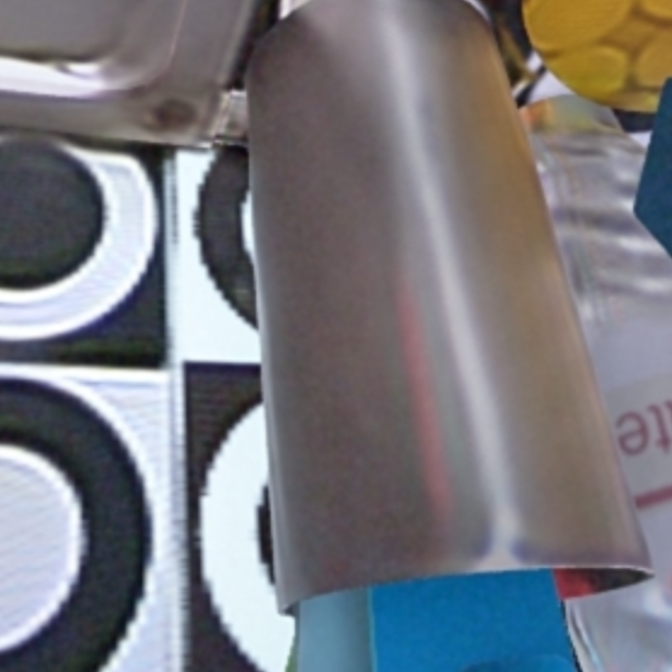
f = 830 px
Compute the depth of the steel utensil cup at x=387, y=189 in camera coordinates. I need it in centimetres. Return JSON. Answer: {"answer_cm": 20.2}
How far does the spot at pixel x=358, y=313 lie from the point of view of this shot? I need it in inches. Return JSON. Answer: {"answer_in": 7.6}
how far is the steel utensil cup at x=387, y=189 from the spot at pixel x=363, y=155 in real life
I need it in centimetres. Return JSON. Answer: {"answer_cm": 1.2}
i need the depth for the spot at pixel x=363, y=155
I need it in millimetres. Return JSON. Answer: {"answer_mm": 207}
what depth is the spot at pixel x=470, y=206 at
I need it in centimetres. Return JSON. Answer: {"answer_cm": 20.1}
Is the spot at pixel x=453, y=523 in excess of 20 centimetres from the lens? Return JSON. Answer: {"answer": false}
